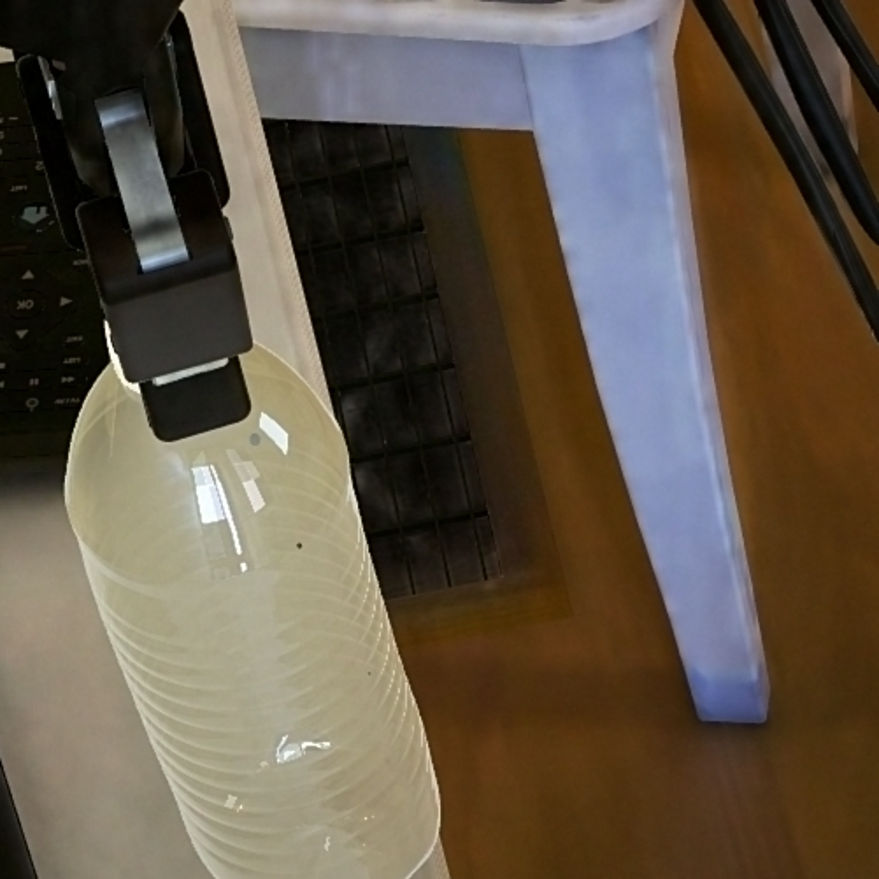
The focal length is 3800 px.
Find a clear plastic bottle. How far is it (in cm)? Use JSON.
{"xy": [286, 702], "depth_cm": 87.0}
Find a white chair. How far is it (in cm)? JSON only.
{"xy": [367, 57], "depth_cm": 152.8}
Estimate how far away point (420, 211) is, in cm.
205.5
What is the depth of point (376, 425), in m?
1.980
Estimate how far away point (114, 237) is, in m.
0.722
